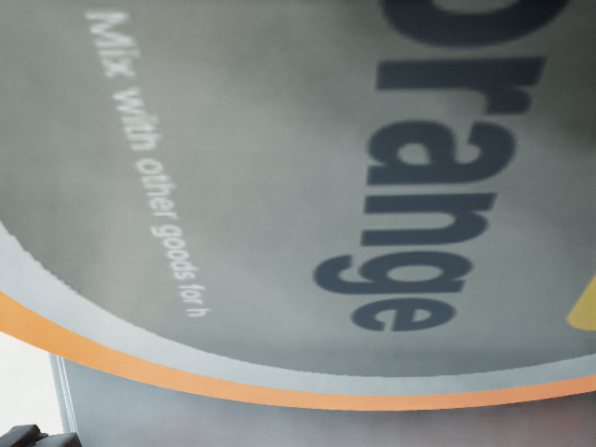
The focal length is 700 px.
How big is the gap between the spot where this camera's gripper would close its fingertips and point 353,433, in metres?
0.014

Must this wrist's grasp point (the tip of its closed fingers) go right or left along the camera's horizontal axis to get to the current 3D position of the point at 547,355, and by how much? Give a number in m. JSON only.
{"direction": "right", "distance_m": 0.022}

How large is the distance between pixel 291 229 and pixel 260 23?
0.88 inches

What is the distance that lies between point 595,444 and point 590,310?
50 millimetres

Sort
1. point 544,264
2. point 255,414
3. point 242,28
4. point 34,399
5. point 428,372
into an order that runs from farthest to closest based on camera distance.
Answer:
point 34,399 → point 255,414 → point 428,372 → point 544,264 → point 242,28

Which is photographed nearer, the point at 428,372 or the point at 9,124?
the point at 9,124

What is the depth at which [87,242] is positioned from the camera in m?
0.061

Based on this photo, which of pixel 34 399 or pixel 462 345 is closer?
pixel 462 345

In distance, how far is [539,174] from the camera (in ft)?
0.177

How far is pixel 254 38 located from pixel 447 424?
0.293 feet

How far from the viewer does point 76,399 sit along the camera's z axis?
12.0 cm

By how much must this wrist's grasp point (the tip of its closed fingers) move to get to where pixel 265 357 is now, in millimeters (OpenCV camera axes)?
(-11, -20, -18)

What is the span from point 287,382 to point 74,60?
5.7cm

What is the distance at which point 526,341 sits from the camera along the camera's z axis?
8.0 cm

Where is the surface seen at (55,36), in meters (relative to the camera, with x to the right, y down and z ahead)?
(-0.015, -0.011, 0.042)

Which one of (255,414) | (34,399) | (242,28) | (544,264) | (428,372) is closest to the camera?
(242,28)

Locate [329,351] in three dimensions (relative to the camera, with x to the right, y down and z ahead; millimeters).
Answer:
(4, 15, 82)

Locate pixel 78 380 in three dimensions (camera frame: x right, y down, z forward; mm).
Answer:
(-38, 27, 121)

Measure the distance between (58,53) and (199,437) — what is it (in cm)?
8.5

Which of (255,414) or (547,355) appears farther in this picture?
(255,414)

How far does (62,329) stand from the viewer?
0.252 ft

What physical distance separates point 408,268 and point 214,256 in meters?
0.018

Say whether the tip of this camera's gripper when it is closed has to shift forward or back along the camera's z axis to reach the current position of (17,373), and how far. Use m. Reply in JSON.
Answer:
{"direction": "forward", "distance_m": 1.378}

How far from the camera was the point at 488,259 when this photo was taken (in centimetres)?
6.5

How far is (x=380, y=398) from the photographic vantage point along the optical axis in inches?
3.79

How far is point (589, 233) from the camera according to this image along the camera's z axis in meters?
0.061

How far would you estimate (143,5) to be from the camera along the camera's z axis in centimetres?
4.0
